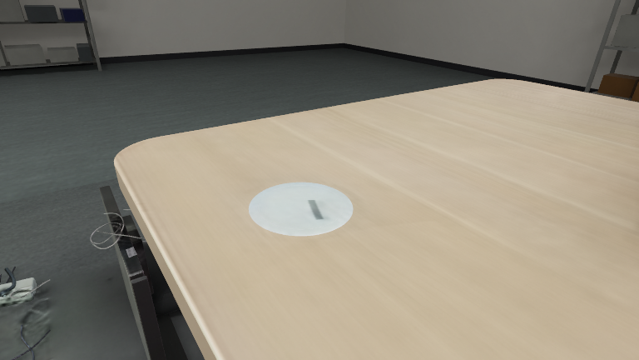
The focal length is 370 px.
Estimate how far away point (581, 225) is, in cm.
25.1
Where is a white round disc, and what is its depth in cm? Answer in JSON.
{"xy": [319, 206], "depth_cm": 26.3}
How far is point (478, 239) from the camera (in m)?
0.23
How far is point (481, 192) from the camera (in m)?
0.29
